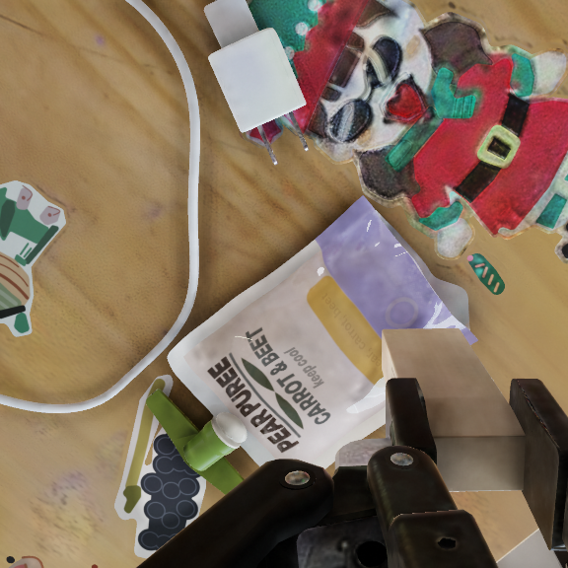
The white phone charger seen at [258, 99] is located 14cm from the end effector's fingertips.
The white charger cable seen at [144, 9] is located 18cm from the end effector's fingertips.
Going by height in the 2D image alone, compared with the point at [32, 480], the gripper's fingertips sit higher.
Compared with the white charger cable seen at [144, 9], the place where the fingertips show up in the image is lower.
